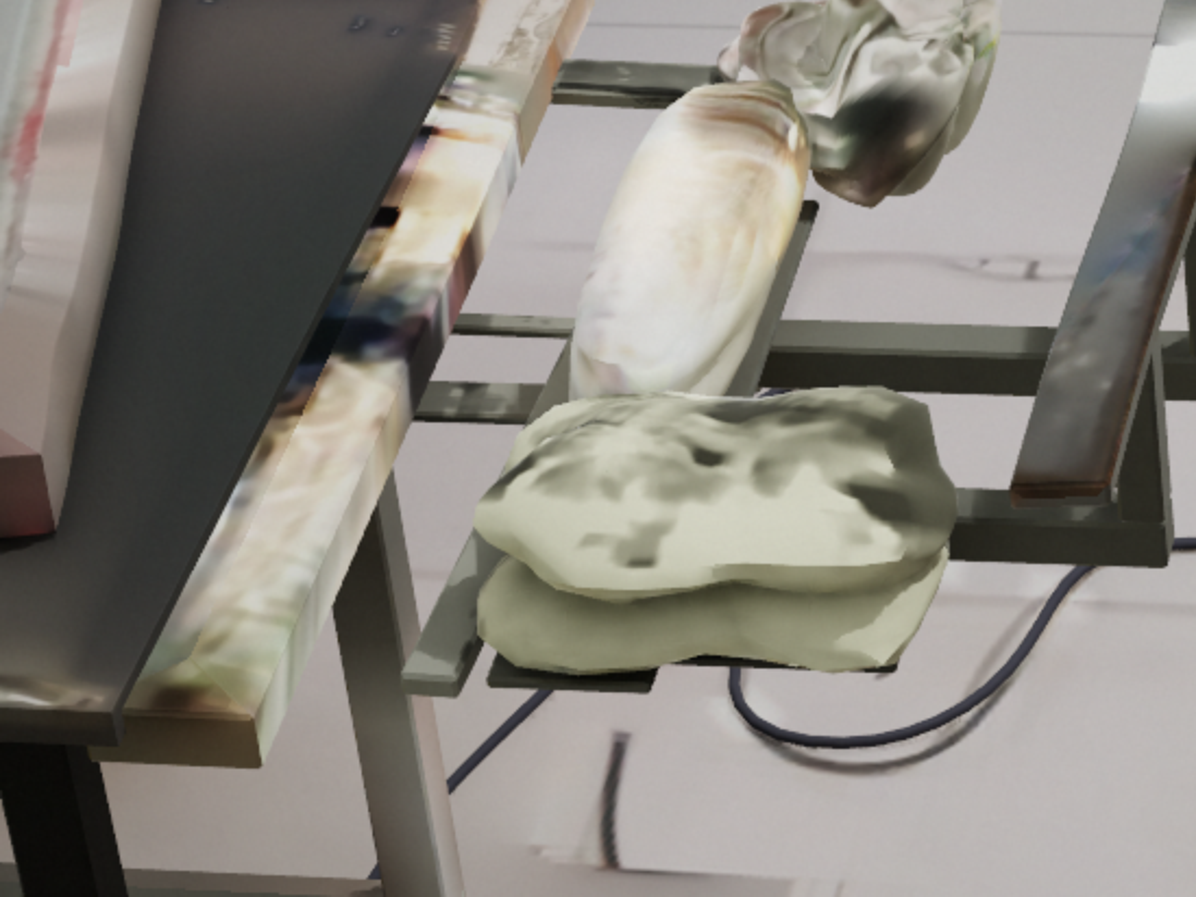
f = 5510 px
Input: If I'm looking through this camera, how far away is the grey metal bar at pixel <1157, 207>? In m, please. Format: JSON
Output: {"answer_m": 2.31}
